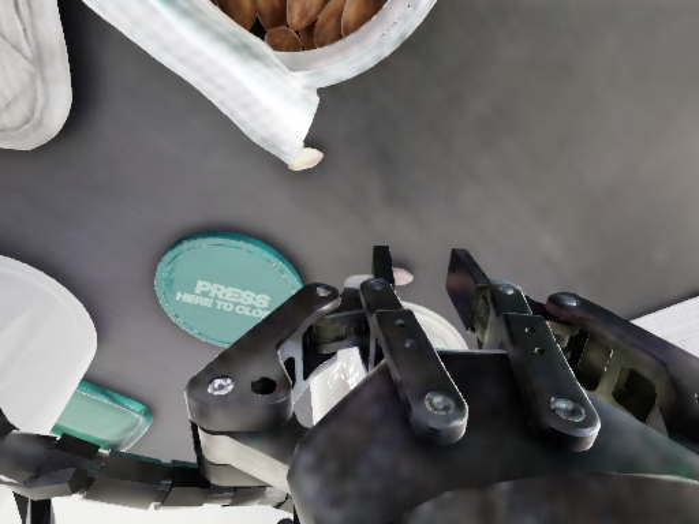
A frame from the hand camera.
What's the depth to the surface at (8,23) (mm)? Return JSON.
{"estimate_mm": 127}
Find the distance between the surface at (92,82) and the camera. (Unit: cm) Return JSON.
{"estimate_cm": 15.3}
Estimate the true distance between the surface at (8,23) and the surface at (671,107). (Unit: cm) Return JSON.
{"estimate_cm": 25.8}
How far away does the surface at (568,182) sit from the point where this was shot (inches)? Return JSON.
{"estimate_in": 6.9}
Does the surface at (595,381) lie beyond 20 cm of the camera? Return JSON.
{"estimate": false}
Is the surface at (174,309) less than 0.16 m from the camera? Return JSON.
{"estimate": false}
